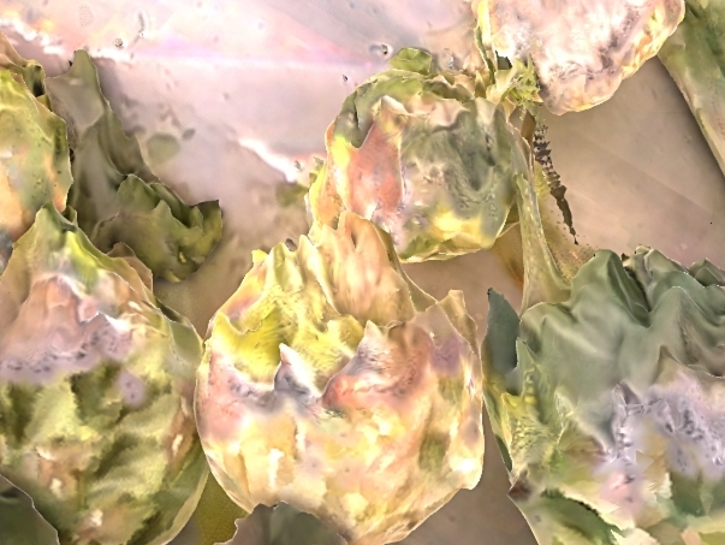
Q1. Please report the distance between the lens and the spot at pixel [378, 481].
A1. 1019 millimeters

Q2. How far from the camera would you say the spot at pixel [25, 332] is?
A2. 1065 millimeters

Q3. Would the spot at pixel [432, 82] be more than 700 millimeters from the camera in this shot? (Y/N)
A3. Y

